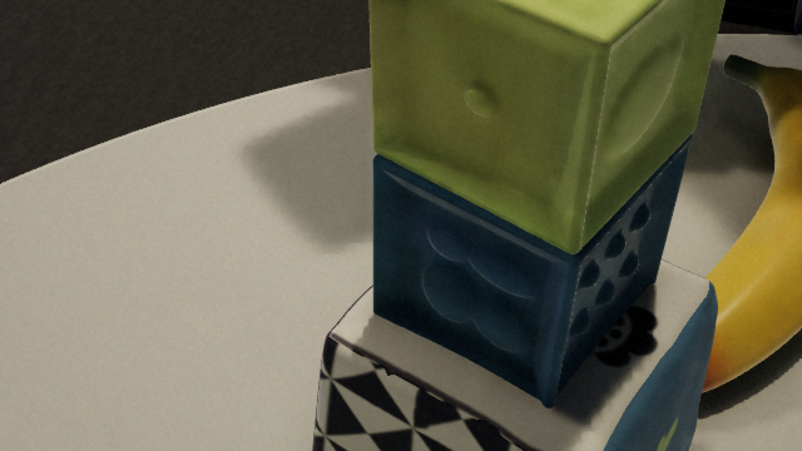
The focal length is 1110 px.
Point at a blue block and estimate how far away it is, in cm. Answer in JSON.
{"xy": [563, 303], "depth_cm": 23.7}
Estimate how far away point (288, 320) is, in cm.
38.9
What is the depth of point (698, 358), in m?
0.297
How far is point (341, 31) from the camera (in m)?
1.848
